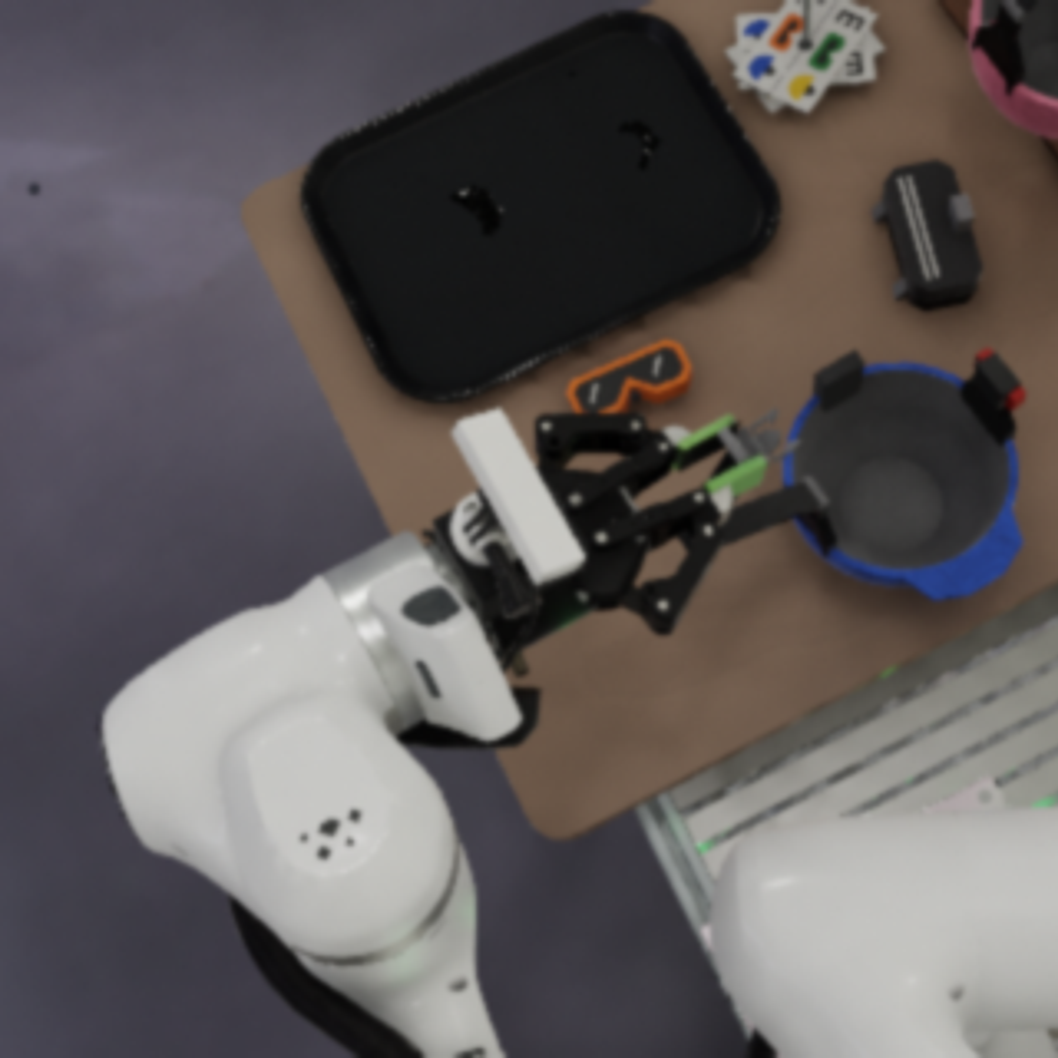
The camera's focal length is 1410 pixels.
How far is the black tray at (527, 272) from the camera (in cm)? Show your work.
Actual size: about 34.8 cm
Edges: (342, 297), (730, 110)
Apparent size = sqrt((730 - 342)^2 + (297 - 110)^2) = 431 px
Distance from the camera = focal length * actual size / apparent size = 1410 * 34.8 / 431 = 113.8 cm
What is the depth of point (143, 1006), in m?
1.819
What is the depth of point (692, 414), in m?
1.071
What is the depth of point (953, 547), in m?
0.990
